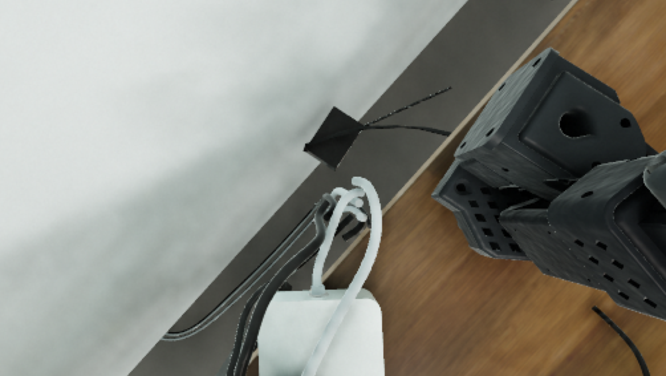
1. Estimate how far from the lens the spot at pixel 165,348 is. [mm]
925mm
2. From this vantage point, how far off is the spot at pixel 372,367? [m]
0.196m
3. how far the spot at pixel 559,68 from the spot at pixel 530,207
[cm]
6.9cm
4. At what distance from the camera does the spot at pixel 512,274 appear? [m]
0.231m
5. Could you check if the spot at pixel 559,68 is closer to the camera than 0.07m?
nope
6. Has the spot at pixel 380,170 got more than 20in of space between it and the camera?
yep
